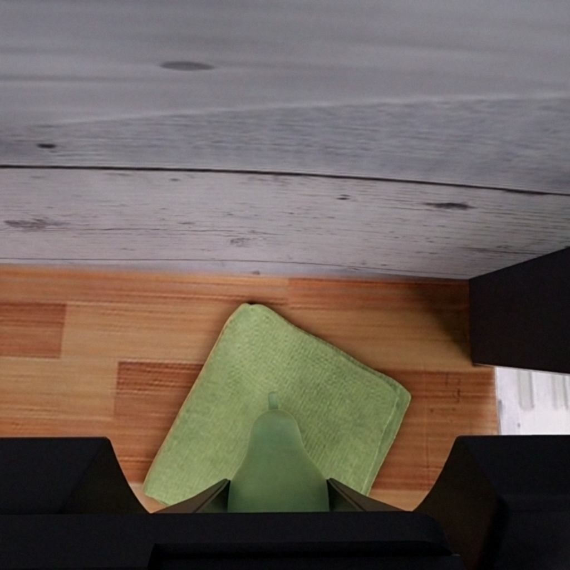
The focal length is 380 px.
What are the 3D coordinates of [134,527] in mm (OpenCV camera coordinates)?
(-14, 23, 37)

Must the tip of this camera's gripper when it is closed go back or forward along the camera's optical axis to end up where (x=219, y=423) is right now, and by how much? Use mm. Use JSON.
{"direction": "forward", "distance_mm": 40}

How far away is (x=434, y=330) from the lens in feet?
0.682

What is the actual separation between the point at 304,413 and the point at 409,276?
3.69 inches

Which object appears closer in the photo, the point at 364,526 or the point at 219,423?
the point at 364,526

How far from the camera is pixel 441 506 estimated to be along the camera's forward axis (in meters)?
0.055

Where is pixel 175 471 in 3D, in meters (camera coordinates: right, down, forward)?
(-0.053, 0.091, 0.184)

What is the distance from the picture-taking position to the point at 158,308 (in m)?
0.206

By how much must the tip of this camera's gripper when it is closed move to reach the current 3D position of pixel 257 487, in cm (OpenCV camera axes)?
(-0.6, -0.8, -1.4)

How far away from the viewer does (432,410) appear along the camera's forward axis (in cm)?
20.2

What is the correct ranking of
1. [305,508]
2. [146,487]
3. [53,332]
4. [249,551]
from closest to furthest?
1. [249,551]
2. [305,508]
3. [146,487]
4. [53,332]

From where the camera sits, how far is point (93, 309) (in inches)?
8.07

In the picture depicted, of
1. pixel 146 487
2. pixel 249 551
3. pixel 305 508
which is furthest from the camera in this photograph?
pixel 146 487

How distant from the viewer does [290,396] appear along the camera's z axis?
19.2 centimetres

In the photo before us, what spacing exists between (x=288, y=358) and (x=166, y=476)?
0.268ft

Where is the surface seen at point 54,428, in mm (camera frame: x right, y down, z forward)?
(-119, 74, 196)

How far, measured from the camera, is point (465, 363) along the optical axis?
0.674ft

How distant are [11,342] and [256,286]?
0.437 ft

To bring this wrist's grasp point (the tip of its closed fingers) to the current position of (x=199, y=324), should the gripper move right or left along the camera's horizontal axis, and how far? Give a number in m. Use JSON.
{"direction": "left", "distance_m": 0.043}

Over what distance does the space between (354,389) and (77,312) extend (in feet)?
0.503

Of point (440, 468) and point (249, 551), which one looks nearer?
point (249, 551)

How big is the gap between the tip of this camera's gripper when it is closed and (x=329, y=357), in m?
0.068

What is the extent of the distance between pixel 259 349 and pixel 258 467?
6.4cm

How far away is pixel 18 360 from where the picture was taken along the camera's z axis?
0.657 ft

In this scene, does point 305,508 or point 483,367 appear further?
point 483,367

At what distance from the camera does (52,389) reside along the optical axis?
19.8 centimetres

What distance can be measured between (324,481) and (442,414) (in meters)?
0.090
